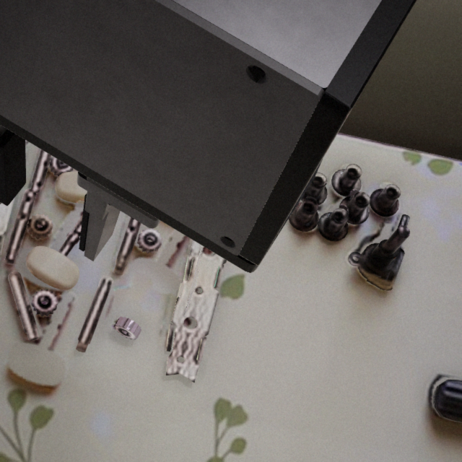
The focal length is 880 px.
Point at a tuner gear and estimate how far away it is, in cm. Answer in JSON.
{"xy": [40, 234], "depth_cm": 37.7}
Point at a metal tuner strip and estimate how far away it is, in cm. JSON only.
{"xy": [201, 304], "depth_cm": 37.6}
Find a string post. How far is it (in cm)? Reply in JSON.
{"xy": [123, 253], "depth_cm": 37.9}
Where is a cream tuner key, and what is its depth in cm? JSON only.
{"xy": [58, 263], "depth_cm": 37.0}
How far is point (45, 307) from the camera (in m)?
0.363
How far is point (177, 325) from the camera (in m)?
0.370
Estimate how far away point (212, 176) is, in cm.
20.8
